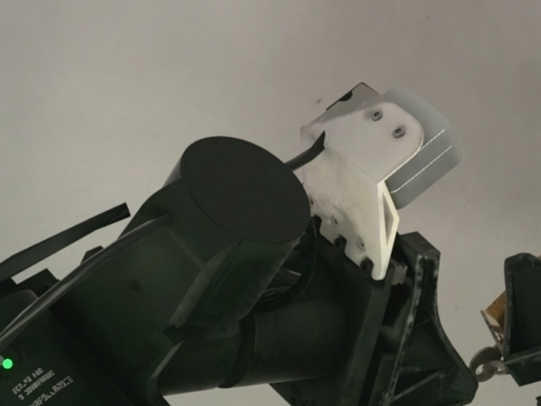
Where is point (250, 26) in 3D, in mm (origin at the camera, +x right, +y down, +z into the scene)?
(-13, -110, 1212)

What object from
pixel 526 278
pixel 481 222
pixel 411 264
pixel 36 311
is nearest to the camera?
pixel 36 311

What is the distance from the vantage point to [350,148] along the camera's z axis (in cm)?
81.7

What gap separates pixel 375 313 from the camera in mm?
832

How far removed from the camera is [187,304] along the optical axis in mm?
750

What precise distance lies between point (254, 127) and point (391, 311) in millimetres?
362

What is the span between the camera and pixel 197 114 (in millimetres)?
1201

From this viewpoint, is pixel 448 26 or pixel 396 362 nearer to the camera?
pixel 396 362

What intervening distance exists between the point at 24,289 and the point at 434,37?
19.20 inches

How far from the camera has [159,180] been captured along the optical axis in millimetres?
1193

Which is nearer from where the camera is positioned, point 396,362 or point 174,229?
point 174,229

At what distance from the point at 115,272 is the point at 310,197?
5.33 inches

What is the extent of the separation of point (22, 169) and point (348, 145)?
1.399 feet

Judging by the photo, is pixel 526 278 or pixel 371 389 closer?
pixel 371 389

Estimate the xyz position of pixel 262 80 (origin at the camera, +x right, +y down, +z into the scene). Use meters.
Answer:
(-0.005, -0.076, 1.203)

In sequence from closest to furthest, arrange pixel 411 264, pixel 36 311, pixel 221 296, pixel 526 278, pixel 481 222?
pixel 36 311
pixel 221 296
pixel 411 264
pixel 526 278
pixel 481 222

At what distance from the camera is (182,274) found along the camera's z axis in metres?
0.735

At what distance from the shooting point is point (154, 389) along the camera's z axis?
2.526 feet

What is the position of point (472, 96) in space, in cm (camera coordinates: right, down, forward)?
(12.4, -6.5, 118.8)

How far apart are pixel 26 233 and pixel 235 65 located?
6.53 inches

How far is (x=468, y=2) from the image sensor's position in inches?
47.38

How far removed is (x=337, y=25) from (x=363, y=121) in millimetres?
389

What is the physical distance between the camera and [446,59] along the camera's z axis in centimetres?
119.6
